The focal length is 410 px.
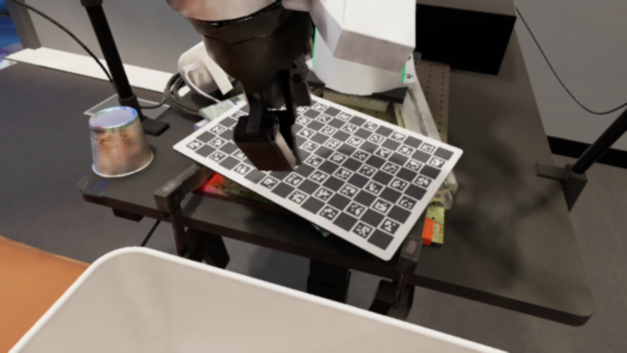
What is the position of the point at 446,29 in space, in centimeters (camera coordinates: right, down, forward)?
(26.3, -29.1, 80.4)

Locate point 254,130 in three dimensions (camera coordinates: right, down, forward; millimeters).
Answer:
(-39, -31, 271)

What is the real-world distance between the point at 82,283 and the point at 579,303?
0.432 metres

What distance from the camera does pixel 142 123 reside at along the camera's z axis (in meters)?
0.617

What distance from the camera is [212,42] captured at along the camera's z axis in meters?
0.243

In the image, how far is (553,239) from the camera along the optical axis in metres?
0.467

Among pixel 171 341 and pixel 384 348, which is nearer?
pixel 384 348

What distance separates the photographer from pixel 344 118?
544 mm

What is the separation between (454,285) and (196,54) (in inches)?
19.05

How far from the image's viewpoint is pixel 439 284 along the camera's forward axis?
41.9 cm

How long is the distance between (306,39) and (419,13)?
625 mm

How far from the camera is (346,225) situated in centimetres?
40.6

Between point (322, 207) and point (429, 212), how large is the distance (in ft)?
0.464

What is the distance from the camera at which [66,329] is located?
24.7 cm

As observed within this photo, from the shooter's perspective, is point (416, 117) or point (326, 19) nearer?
point (326, 19)

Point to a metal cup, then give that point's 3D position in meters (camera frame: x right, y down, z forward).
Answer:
(125, 156), at (-0.239, -0.025, 0.518)

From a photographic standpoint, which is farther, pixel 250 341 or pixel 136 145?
pixel 136 145

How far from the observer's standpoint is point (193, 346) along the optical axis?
1.075ft
